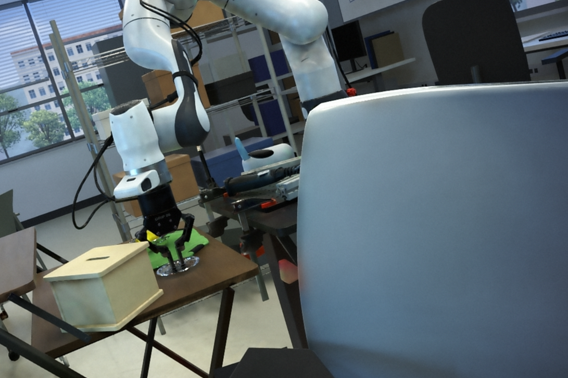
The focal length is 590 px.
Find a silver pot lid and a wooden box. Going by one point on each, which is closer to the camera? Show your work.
Silver pot lid: at (167, 270), depth ≈ 127.9 cm
Wooden box: at (92, 299), depth ≈ 106.6 cm
Comparison: 106.6 < 127.9
Closer to the camera: wooden box
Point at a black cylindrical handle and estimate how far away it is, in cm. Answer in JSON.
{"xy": [235, 188], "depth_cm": 157.1}
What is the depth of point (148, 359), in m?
1.730
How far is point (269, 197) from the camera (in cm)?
147.5
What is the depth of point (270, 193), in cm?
152.1
